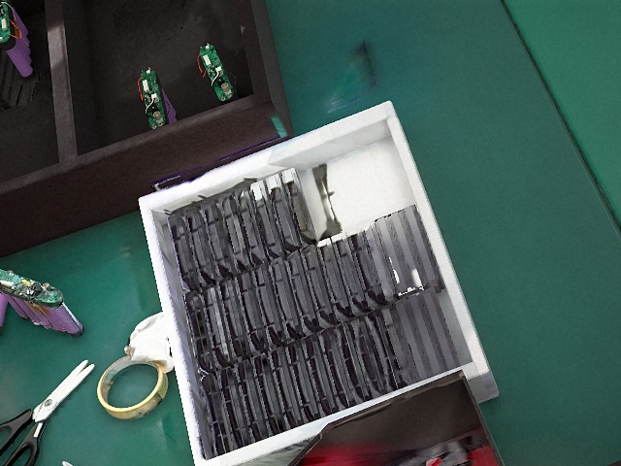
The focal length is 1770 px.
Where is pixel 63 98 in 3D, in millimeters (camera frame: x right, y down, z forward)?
(-337, -183, 2407)

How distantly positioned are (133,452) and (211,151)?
0.42 meters

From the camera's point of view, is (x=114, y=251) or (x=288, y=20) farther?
(x=288, y=20)

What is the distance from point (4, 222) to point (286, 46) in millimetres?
471

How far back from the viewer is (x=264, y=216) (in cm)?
225.5

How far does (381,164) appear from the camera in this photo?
2.28 m

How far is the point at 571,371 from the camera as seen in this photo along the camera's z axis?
79.92 inches

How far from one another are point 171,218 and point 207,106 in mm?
216

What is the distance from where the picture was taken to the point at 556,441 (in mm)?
1982

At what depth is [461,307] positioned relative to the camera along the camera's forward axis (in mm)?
2061

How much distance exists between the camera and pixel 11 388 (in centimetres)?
227.9

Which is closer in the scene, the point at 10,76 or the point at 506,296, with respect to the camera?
the point at 506,296

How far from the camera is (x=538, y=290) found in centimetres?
211.2

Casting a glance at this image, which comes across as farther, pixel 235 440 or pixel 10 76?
pixel 10 76

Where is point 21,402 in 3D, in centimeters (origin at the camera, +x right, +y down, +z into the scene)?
(-36.9, 21.7, 225.9)

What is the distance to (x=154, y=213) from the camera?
7.608ft

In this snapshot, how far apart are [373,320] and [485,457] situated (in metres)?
0.22

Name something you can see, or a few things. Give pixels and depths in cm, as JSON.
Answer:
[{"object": "black-handled scissors", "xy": [45, 414], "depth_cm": 222.3}, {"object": "pale yellow tape roll", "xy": [116, 368], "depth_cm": 222.5}, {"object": "white cloth", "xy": [139, 344], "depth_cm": 221.3}, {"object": "purple battery pack", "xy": [40, 310], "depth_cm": 228.7}]
